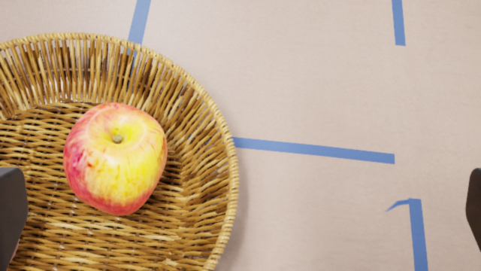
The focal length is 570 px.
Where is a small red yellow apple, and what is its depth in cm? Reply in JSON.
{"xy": [104, 141], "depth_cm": 35.7}
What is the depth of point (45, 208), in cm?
41.1
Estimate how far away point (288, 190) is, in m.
0.44
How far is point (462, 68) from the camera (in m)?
0.51
